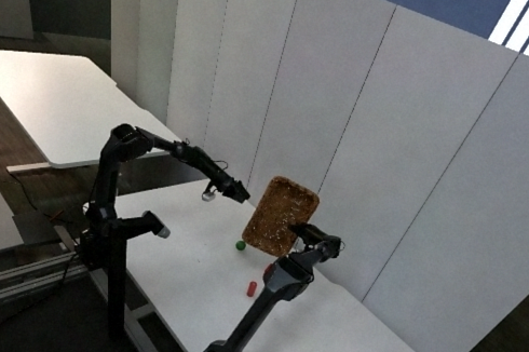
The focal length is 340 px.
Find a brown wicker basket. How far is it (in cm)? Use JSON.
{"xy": [267, 242], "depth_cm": 132.5}
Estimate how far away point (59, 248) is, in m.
2.087
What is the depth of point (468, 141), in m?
1.022
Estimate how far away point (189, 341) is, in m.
1.075
